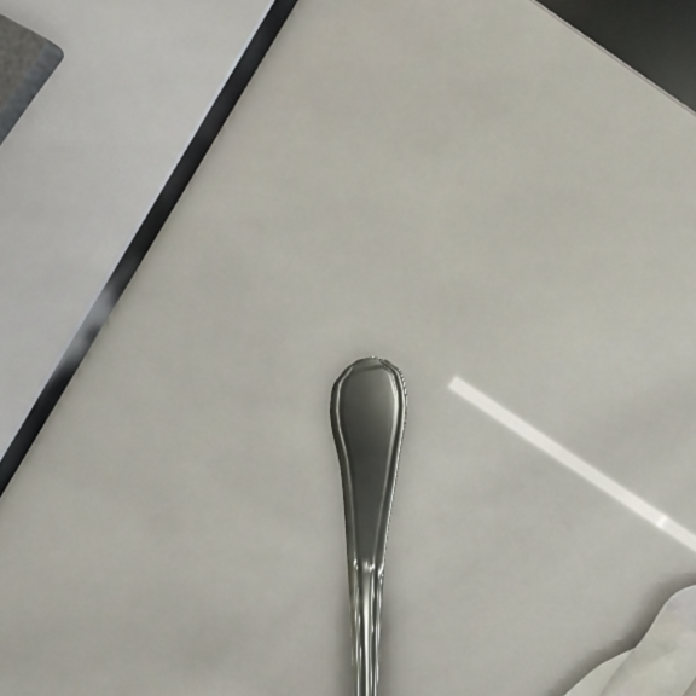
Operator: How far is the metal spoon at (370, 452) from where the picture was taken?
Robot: about 0.221m
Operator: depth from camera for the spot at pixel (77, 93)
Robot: about 0.209m
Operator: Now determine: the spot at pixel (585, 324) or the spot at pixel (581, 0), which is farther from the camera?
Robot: the spot at pixel (581, 0)
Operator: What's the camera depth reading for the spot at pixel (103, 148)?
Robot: about 0.210m
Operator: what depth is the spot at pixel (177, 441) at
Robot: about 0.226m
